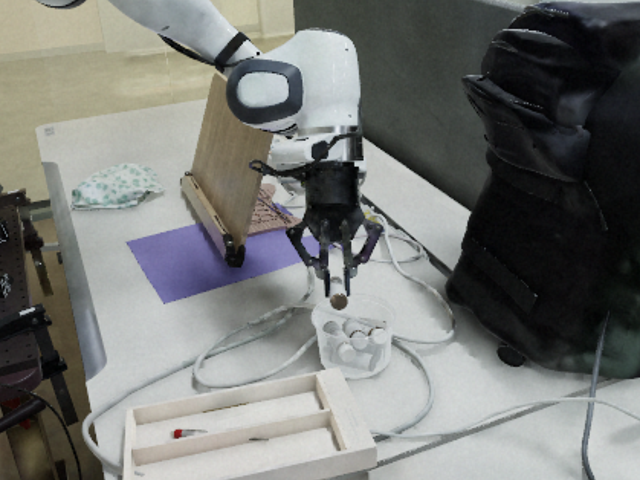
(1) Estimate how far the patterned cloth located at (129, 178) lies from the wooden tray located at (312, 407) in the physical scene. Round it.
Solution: About 86 centimeters.
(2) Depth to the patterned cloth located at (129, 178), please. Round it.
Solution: About 164 centimeters.
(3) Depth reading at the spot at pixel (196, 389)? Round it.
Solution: About 102 centimeters.
